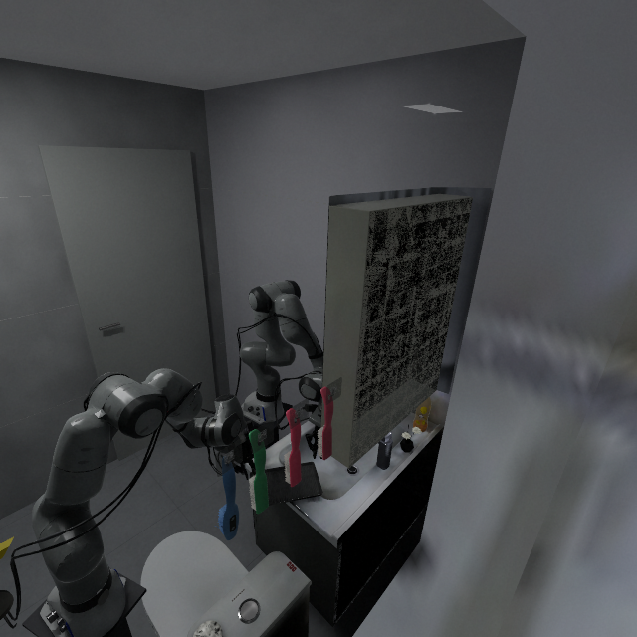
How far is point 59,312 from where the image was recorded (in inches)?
81.48

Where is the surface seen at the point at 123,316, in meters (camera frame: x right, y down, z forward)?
(-1.232, -0.016, 2.313)

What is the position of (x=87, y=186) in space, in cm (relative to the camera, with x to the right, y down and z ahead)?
(-124.5, -70.9, 196.5)

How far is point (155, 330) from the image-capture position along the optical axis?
98.50 inches

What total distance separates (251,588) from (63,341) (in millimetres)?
1759

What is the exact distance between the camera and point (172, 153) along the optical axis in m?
2.240

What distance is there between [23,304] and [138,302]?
58.5 centimetres

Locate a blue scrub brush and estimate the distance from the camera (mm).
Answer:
[228, 524], 794 mm

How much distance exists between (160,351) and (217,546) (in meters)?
1.407

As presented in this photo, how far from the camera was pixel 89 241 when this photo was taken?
2.049 meters

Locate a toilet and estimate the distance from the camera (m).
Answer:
[284,588], 1.156 m

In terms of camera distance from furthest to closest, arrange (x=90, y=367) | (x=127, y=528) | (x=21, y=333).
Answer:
(x=90, y=367)
(x=127, y=528)
(x=21, y=333)

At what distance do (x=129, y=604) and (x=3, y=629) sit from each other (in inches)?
49.85

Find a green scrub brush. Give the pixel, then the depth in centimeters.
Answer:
(256, 482), 82.2 centimeters

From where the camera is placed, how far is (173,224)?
2375 mm

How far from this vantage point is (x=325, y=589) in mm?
1402

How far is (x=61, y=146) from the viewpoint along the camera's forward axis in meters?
1.835

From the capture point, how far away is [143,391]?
0.879 m

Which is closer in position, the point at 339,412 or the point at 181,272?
the point at 339,412

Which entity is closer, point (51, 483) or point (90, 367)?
point (51, 483)

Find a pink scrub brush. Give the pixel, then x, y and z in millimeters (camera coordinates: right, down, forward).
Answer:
(327, 446), at (26, 352, 1005)
